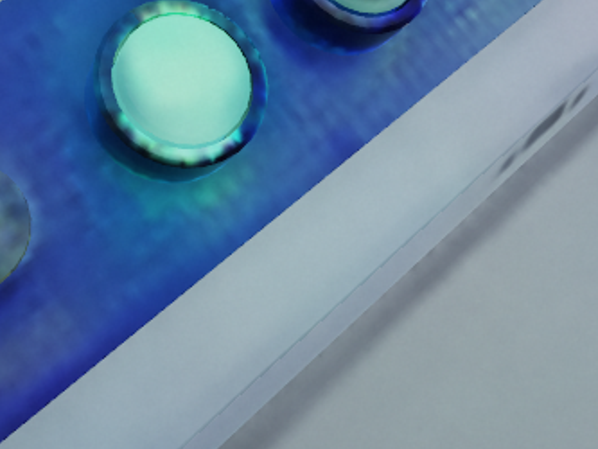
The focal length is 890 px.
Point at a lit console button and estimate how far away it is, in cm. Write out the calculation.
Position in the image: (173, 96)
Edge pixels: (124, 45), (240, 118)
Size in the image = √((240 − 124)² + (118 − 45)²) = 137 px
Real size ≈ 2.5 cm
Distance = focal length × real size / size in the image = 890 × 2.5 / 137 = 16.2 cm
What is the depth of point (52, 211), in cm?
16.4
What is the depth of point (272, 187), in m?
0.177
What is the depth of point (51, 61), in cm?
17.3
